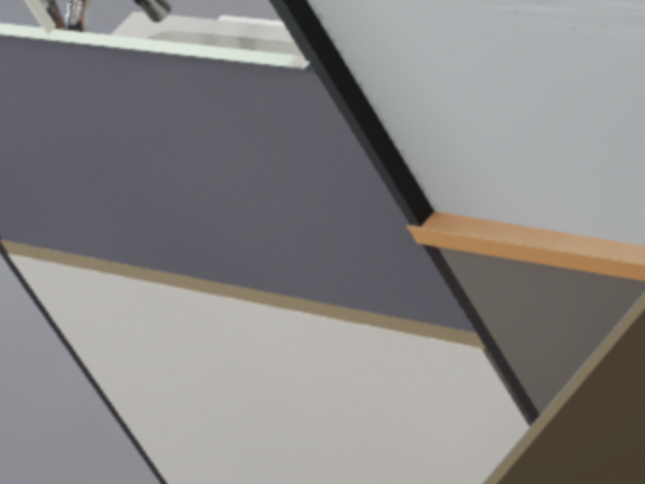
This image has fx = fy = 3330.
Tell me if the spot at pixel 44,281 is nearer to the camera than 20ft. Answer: yes
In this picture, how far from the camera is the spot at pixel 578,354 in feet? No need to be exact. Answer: 6
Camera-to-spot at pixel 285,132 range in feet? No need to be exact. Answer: 6
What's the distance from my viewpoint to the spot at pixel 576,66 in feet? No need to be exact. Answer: 5
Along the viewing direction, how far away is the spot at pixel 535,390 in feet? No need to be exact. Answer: 6
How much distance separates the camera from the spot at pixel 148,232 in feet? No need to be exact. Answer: 6
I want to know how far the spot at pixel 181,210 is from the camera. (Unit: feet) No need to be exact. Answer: 6
